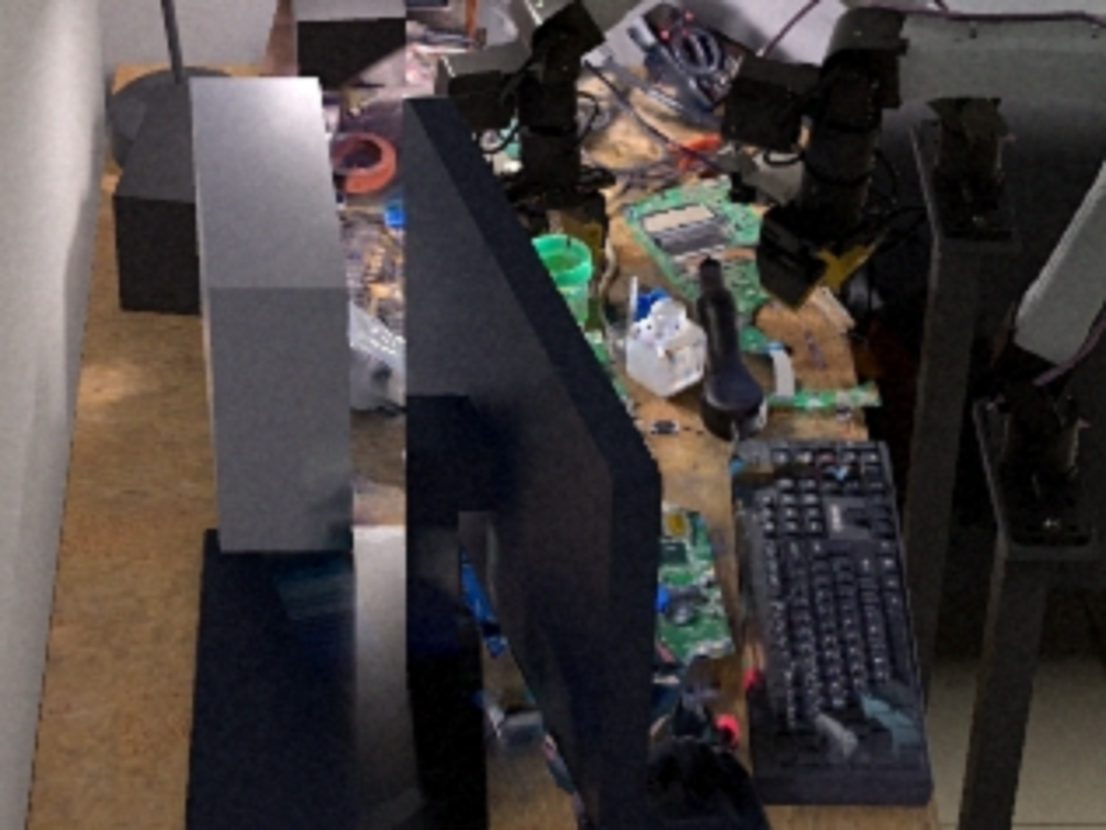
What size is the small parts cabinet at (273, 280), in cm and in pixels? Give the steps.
Real size ≈ 41.5 cm
Edges: (263, 77), (287, 549)
Size in the image = √((287 - 263)² + (549 - 77)²) = 473 px
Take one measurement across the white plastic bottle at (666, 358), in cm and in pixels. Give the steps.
Real size ≈ 8.7 cm
Edges: (666, 298), (666, 395)
Size in the image = 395 - 298 = 97 px
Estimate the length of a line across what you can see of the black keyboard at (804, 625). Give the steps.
Real size ≈ 13.6 cm
Edges: (742, 630), (909, 618)
Size in the image = √((909 - 742)² + (630 - 618)²) = 167 px
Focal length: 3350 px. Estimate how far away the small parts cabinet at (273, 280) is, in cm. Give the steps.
Distance = focal length · real size / size in the image = 3350 · 41.5 / 473 = 293.9 cm
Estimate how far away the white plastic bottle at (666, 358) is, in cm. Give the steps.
Distance = focal length · real size / size in the image = 3350 · 8.7 / 97 = 300.5 cm
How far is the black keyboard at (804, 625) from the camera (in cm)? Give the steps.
Distance = focal length · real size / size in the image = 3350 · 13.6 / 167 = 272.8 cm
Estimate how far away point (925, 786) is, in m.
2.557
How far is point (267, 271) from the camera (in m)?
2.646
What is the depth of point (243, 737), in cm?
260.3
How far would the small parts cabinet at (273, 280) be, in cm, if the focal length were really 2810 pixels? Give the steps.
Distance = focal length · real size / size in the image = 2810 · 41.5 / 473 = 246.5 cm
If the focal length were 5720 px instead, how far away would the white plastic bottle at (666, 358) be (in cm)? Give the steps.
Distance = focal length · real size / size in the image = 5720 · 8.7 / 97 = 513.0 cm
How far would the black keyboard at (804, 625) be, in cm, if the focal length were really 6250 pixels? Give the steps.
Distance = focal length · real size / size in the image = 6250 · 13.6 / 167 = 509.0 cm
